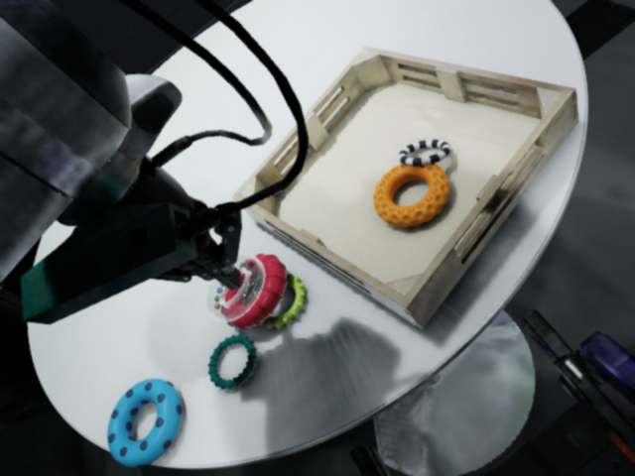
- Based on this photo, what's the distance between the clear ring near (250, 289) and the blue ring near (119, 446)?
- ~0.226 m
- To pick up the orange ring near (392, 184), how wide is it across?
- ~0.085 m
